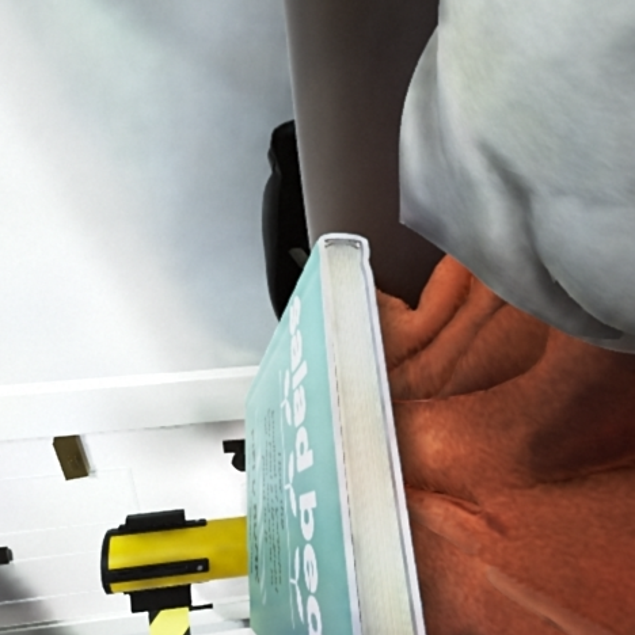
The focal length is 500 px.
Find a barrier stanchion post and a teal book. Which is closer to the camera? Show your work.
Barrier stanchion post: pixel (174, 559), depth ≈ 52.9 cm
Teal book: pixel (319, 403), depth ≈ 17.7 cm
Comparison: 17.7 < 52.9
Closer to the camera: teal book
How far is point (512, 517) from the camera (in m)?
0.140
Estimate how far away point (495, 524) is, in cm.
14.2
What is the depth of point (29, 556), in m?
1.255
